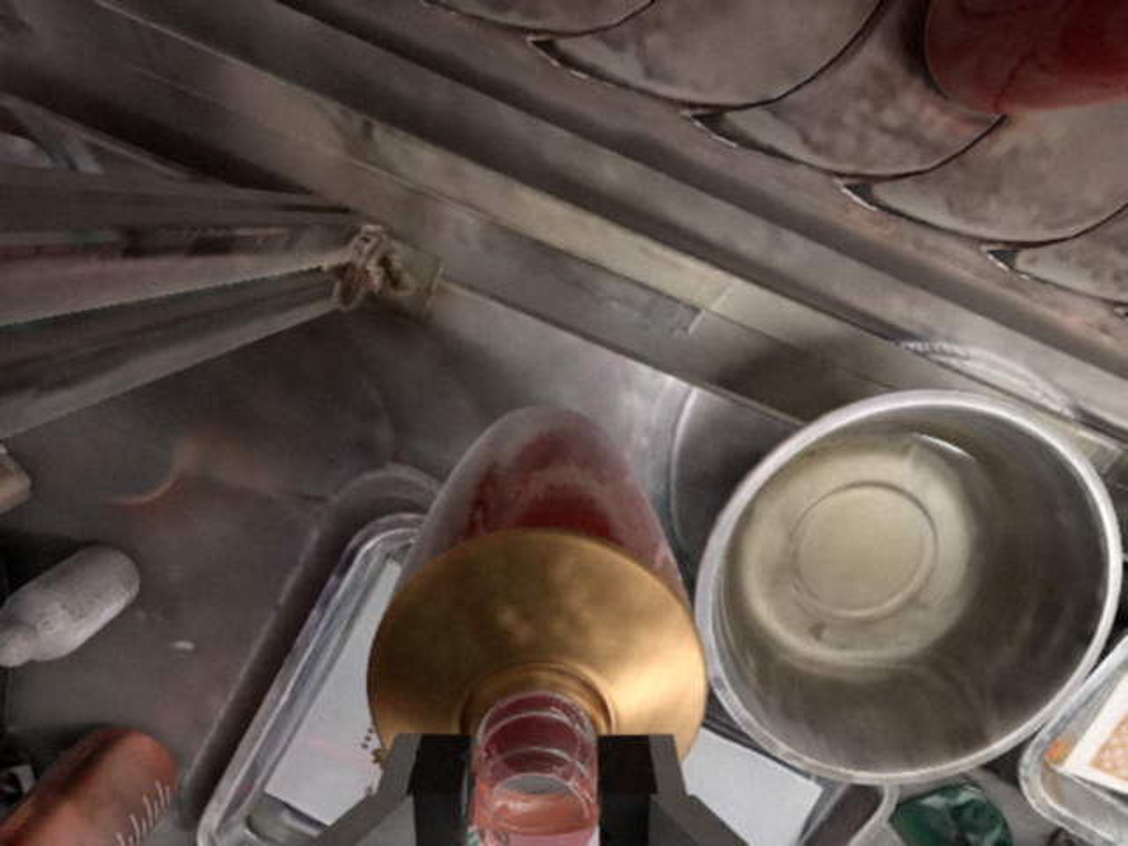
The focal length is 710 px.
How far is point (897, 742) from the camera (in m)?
0.38
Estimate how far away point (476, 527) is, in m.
0.16
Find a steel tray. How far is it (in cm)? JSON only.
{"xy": [314, 647], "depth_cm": 38.1}
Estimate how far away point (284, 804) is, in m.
0.42
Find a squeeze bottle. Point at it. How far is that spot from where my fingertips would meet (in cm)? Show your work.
Where the fingertips would meet: at (536, 757), depth ≈ 14.1 cm
Squeeze bottle: at (60, 624), depth ≈ 32.9 cm
Forward = object depth - fingertip depth = 32.9 - 14.1 = 18.8 cm
Right of the fingertips ≈ -22.6 cm
Down from the fingertips ≈ 2.7 cm
Distance = sqrt(forward^2 + right^2 + down^2) = sqrt(18.8^2 + (-22.6)^2 + 2.7^2) = 29.5 cm
